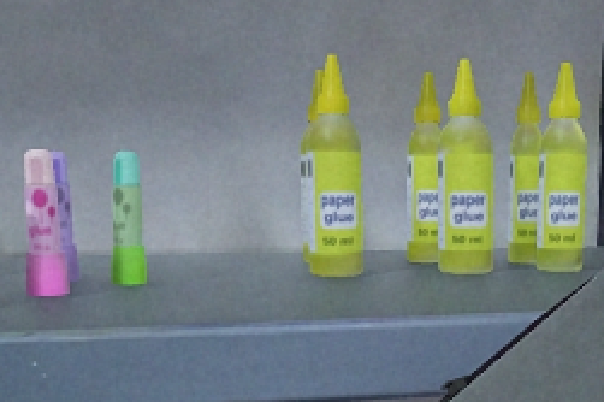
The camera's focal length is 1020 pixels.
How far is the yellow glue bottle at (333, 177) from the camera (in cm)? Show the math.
Real size ≈ 9.6 cm
Edge pixels: (332, 113), (337, 276)
Size in pixels = √((337 - 332)² + (276 - 113)²) = 163 px
Distance from the camera = focal length · real size / size in pixels = 1020 · 9.6 / 163 = 60.1 cm
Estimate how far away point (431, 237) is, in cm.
70.3
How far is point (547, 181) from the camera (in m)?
0.641
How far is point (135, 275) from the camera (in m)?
0.564
